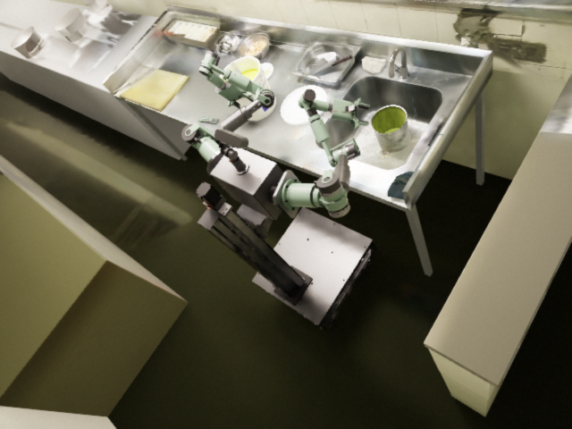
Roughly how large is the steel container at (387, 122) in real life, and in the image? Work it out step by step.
Physical size ≈ 25.3 cm
Edges: (387, 105), (392, 152)
Apparent size = √((392 − 387)² + (152 − 105)²) = 47 px
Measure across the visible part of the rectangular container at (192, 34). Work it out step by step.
Physical size ≈ 17.1 cm
Edges: (190, 44), (196, 22)
Apparent size = √((196 − 190)² + (44 − 22)²) = 23 px
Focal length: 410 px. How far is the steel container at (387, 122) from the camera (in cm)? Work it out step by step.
Distance from the camera = focal length × physical size ÷ apparent size = 410 × 25.3 ÷ 47 = 220.7 cm
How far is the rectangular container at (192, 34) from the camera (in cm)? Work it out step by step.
Distance from the camera = focal length × physical size ÷ apparent size = 410 × 17.1 ÷ 23 = 304.8 cm
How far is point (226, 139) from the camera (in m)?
1.600
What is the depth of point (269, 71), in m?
2.582
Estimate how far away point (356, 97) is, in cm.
232.6
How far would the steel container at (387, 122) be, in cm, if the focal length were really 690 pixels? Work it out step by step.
Distance from the camera = focal length × physical size ÷ apparent size = 690 × 25.3 ÷ 47 = 371.4 cm
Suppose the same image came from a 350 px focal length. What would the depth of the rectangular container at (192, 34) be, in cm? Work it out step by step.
Distance from the camera = focal length × physical size ÷ apparent size = 350 × 17.1 ÷ 23 = 260.2 cm
